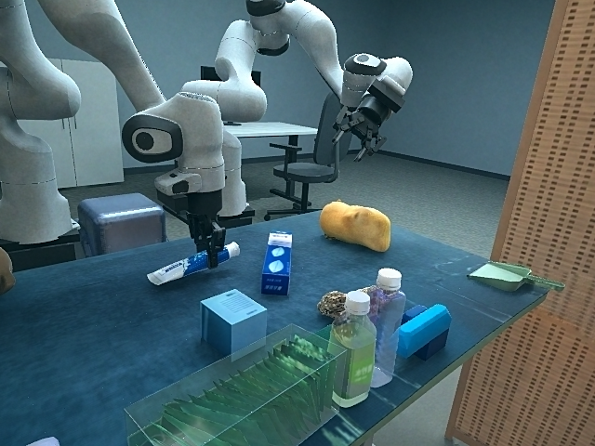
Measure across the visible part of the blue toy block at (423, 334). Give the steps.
True span ≈ 8.1 cm
Edges: (420, 358), (427, 309)
Span in the image = √((427 - 420)² + (358 - 309)²) = 49 px
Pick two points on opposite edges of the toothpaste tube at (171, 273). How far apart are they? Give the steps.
True span ≈ 11.7 cm
Edges: (151, 282), (206, 259)
Span in the image = √((206 - 151)² + (282 - 259)²) = 60 px
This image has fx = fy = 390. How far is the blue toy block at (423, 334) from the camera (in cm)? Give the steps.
Depth = focal length × true span / span in the image = 390 × 8.1 / 49 = 64.5 cm
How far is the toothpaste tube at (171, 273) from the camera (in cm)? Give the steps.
Depth = focal length × true span / span in the image = 390 × 11.7 / 60 = 76.0 cm
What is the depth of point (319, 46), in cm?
115.0
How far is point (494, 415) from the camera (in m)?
1.24
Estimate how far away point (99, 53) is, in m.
0.70
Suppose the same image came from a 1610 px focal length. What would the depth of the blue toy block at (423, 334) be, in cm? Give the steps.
Depth = focal length × true span / span in the image = 1610 × 8.1 / 49 = 266.1 cm
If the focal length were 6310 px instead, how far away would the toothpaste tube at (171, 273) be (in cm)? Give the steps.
Depth = focal length × true span / span in the image = 6310 × 11.7 / 60 = 1230.5 cm
